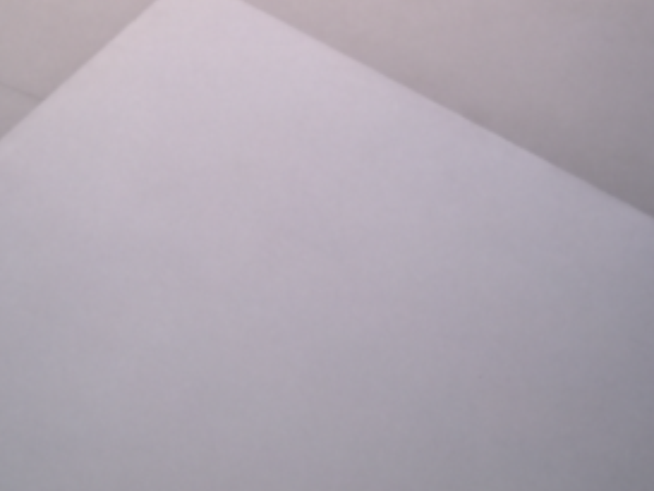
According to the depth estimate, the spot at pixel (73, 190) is 270 millimeters from the camera.
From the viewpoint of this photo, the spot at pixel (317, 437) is 248 millimeters away.
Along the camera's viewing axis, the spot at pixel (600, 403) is 253 millimeters out.
